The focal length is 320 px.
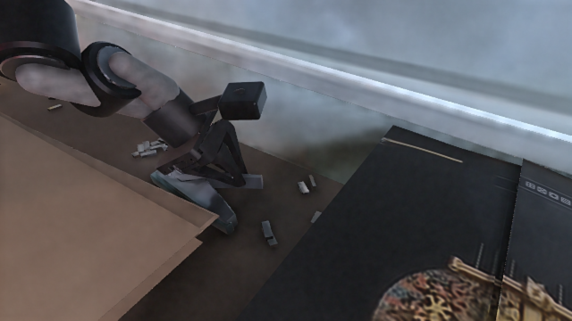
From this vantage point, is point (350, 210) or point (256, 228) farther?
point (256, 228)

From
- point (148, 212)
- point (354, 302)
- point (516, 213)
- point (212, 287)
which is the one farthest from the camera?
point (148, 212)

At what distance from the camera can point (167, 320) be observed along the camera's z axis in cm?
29.7

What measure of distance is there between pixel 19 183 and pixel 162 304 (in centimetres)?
24.8

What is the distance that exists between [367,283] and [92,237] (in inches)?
10.76

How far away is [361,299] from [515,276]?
101 mm

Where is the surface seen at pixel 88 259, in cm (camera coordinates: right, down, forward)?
(-18.6, 9.3, 30.0)

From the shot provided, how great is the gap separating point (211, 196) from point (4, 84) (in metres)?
0.702

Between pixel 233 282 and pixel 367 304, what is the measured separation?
0.176m

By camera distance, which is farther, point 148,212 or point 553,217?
point 148,212

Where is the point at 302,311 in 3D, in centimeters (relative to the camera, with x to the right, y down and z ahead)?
(1.0, 9.0, 18.9)

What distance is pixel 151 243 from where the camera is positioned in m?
0.316

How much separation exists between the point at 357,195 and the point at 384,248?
53 millimetres

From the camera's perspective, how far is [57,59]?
0.833ft

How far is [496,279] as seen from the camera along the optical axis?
0.207 m

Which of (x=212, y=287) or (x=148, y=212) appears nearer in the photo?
(x=212, y=287)

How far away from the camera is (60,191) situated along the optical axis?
37.8cm

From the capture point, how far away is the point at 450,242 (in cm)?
23.1

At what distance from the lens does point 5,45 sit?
231mm

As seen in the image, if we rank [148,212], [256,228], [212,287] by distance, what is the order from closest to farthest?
[212,287], [148,212], [256,228]

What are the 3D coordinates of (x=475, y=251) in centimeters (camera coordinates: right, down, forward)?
(13.4, 6.5, 22.5)

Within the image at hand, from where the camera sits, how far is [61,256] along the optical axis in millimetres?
302

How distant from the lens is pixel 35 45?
0.237m
